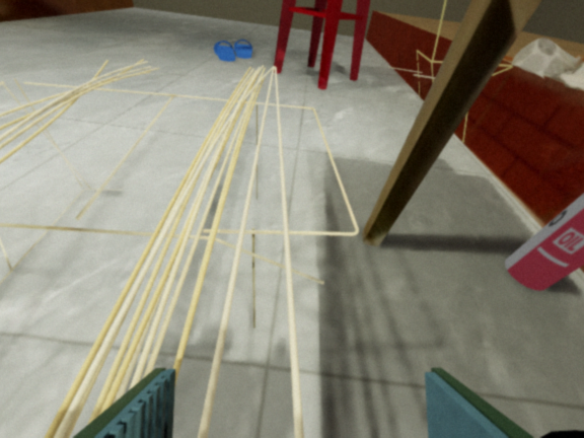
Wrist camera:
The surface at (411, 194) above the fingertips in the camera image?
Yes
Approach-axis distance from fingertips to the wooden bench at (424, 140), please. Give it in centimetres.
Approx. 19.1 centimetres
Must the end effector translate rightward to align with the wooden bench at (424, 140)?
Yes
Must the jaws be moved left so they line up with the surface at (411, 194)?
No
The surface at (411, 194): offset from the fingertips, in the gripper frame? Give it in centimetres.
Right 16.9 centimetres, then up 12.6 centimetres, then forward 25.0 centimetres
